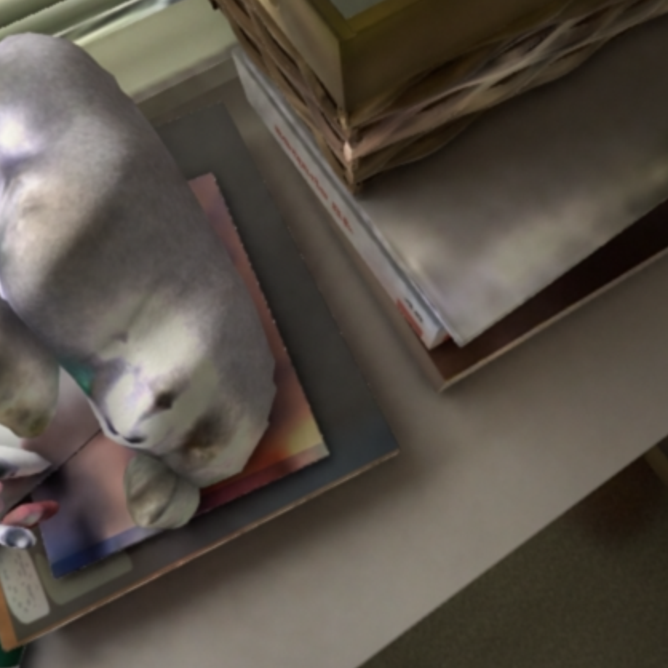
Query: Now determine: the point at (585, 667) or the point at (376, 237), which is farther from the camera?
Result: point at (585, 667)
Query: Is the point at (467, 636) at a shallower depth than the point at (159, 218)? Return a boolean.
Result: False
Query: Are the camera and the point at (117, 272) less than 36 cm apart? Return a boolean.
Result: True
